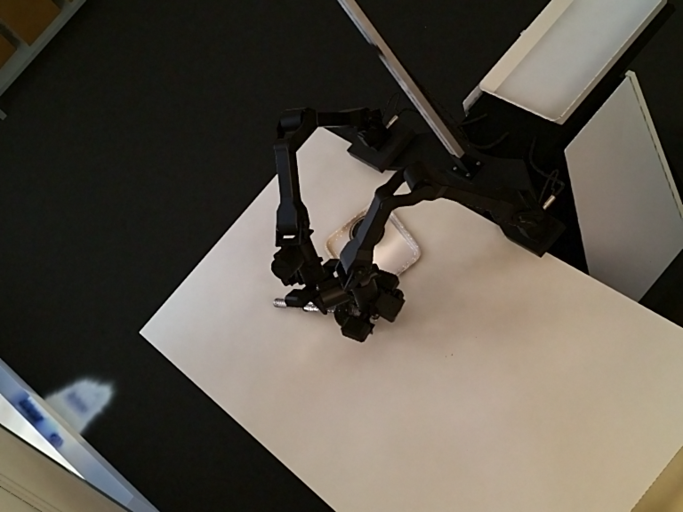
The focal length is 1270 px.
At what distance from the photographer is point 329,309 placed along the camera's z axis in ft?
10.29

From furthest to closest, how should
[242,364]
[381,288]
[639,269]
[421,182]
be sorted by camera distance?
[639,269] > [242,364] > [381,288] > [421,182]

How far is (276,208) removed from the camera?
3513 millimetres

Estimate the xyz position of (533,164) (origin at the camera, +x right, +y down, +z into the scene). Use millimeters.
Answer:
(467, -224, 3108)

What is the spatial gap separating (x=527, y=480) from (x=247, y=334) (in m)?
0.94

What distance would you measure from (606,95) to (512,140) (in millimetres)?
254

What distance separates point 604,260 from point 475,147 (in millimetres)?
493

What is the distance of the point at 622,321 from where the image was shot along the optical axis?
2.75m

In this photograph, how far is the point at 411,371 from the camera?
2964mm

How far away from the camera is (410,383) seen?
9.662 ft

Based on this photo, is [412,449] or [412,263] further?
[412,263]

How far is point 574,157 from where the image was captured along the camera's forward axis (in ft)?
10.27

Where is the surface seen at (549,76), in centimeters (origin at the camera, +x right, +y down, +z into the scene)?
(53.2, -46.1, 326.5)

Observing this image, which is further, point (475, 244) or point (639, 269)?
point (639, 269)

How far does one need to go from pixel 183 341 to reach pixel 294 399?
1.486 feet

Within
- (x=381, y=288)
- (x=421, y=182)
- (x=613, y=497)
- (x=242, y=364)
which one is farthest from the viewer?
(x=242, y=364)

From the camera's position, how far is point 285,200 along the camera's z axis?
3.04 metres

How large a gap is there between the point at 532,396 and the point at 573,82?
2.898 ft

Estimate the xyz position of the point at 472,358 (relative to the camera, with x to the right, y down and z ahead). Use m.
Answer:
(0.298, 0.233, 2.895)

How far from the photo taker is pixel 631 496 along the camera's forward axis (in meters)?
2.52

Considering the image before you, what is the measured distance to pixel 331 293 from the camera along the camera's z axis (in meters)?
2.89

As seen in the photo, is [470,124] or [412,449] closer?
[412,449]

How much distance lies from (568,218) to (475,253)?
0.39m
